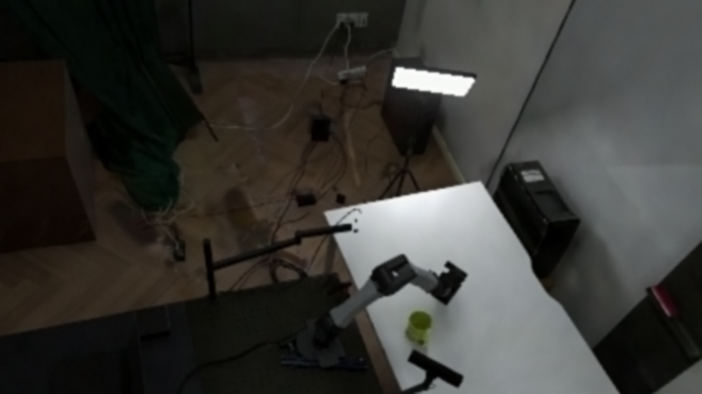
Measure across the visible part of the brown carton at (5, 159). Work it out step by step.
True size ≈ 97.6 cm
Opposite edges: (0, 62), (11, 252)
Apparent size = √((11 − 0)² + (252 − 62)²) = 190 px
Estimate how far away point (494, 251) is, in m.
2.505
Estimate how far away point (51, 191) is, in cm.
278.5
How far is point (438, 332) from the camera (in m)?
2.228
